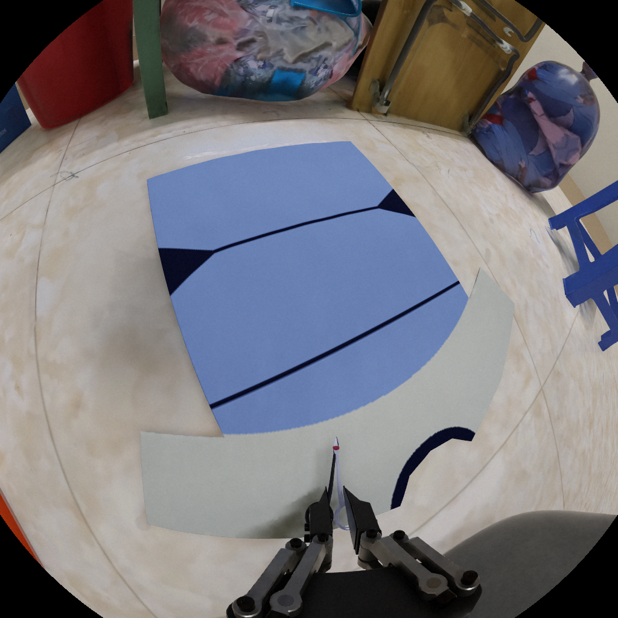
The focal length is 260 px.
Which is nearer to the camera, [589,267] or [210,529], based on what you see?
[210,529]

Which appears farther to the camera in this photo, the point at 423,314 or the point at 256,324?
the point at 423,314

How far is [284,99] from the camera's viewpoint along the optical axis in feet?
1.24

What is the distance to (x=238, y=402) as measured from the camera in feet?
0.63

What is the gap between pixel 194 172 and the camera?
269 millimetres

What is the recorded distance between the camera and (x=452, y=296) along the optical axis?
0.28m

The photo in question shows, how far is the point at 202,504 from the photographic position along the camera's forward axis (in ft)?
0.50

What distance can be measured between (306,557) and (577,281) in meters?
0.72

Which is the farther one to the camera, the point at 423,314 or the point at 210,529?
the point at 423,314

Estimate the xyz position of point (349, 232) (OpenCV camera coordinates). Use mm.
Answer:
(46, -88, 280)

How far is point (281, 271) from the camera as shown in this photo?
0.24m

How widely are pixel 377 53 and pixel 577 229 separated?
66.6 centimetres

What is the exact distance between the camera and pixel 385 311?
0.25 metres

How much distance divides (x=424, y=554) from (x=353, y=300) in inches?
8.49

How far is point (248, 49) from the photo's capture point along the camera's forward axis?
234 millimetres

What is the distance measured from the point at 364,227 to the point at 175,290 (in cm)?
21.8

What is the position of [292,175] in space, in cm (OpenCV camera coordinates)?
(-2.1, -17.1, 29.7)
